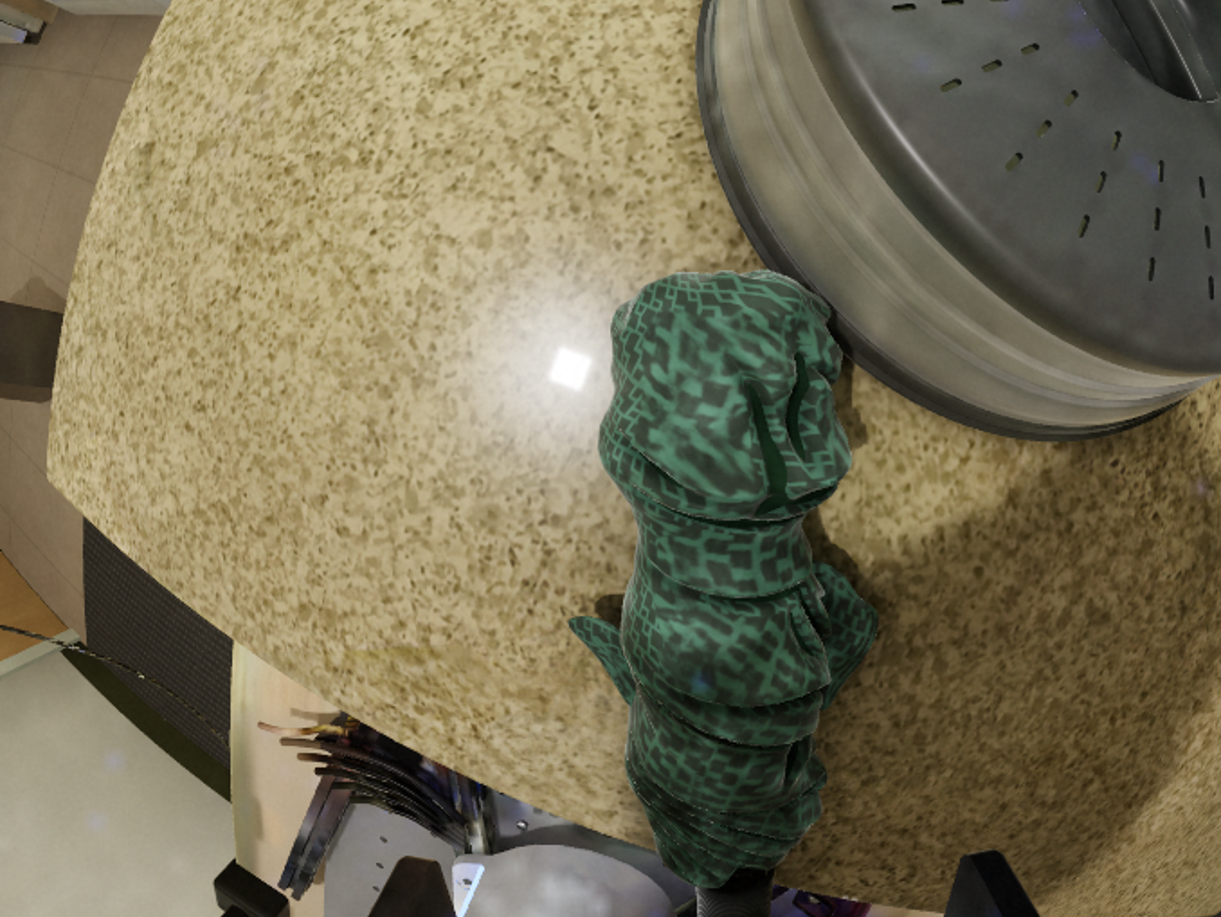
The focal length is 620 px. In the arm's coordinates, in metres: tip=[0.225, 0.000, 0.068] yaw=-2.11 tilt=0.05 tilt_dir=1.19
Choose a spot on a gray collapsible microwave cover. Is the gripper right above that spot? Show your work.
Gray collapsible microwave cover: pixel (1130, 220)
Going straight down, the gripper lands at: (710, 693)
Gap right in the image ≈ 0.100 m
Gap up in the image ≈ 0.124 m
Image right, in the arm's axes = (cos(yaw), sin(yaw)) = (cos(-2.11), sin(-2.11)) = (-0.513, -0.858)
Image up, in the arm's axes = (-sin(yaw), cos(yaw)) = (0.858, -0.513)
Move = gap right * image right + gap up * image up = 0.100 * (-0.513, -0.858) + 0.124 * (0.858, -0.513) = (0.055, -0.149) m
New position = tip + move = (0.225, 0.000) + (0.055, -0.149) = (0.280, -0.149) m
Distance to move = sqrt(0.055^2 + (-0.149)^2) = 0.159 m
Lined up (within 0.02 m)? 0.159 >= 0.02, so no
